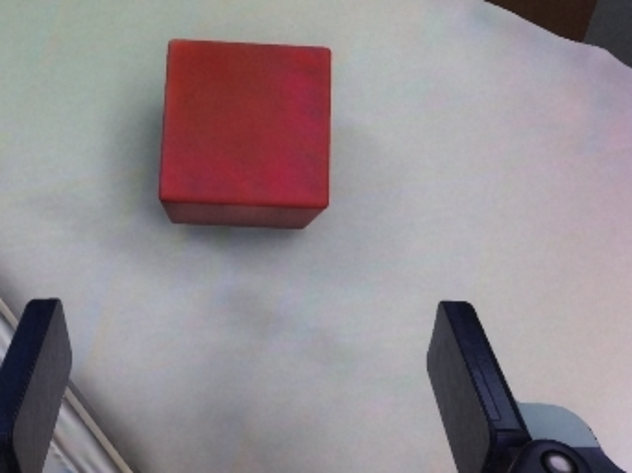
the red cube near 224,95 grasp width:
5 cm
